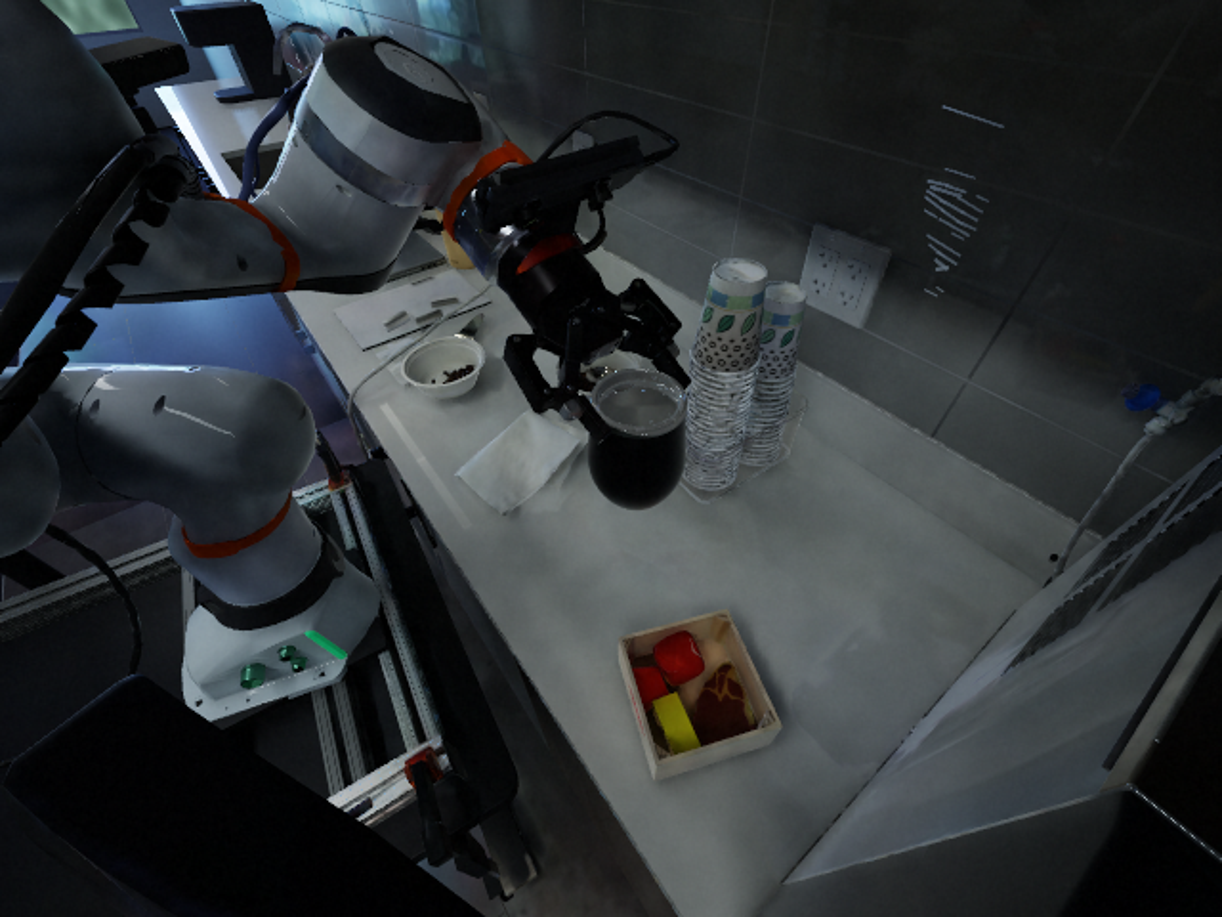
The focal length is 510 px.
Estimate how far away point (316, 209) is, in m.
0.36
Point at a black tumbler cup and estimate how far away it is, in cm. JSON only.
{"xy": [640, 459], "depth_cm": 40.9}
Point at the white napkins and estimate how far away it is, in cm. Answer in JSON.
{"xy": [505, 482], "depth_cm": 80.1}
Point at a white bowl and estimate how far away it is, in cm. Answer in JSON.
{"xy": [432, 358], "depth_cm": 100.1}
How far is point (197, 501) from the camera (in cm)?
39.5
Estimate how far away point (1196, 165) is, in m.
0.42
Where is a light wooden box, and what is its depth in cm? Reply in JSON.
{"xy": [709, 633], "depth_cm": 62.2}
